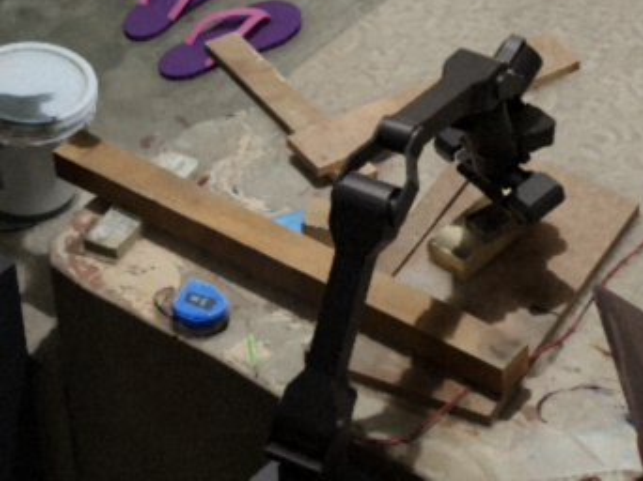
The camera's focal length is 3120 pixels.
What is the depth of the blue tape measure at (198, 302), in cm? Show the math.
Physical size ≈ 6.5 cm
Edges: (176, 324), (214, 287)
Size in the image = sqrt((214 - 176)^2 + (324 - 287)^2) = 53 px
Distance from the camera = focal length * physical size / size in the image = 3120 * 6.5 / 53 = 382.6 cm
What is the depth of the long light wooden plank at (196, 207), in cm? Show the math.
Physical size ≈ 6.8 cm
Edges: (182, 236), (206, 188)
Size in the image = sqrt((206 - 182)^2 + (236 - 188)^2) = 54 px
Distance from the camera = focal length * physical size / size in the image = 3120 * 6.8 / 54 = 392.9 cm
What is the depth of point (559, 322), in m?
3.820
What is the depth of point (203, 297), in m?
3.824
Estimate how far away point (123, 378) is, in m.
3.949
